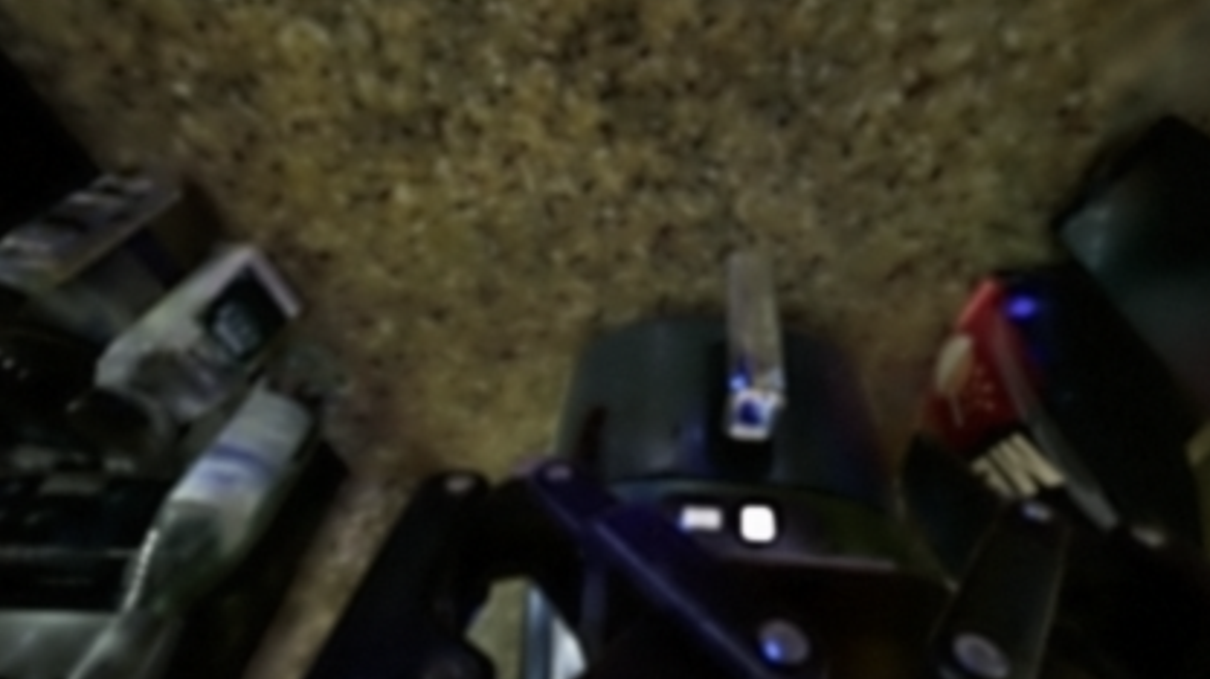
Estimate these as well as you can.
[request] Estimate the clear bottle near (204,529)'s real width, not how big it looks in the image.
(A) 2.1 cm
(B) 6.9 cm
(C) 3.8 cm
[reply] (B)
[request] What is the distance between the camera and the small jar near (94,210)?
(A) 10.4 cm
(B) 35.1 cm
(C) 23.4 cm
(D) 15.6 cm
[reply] (B)
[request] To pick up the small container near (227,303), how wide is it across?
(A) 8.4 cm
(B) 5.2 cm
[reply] (A)
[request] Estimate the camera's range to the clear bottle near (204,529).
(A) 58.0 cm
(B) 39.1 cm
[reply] (B)
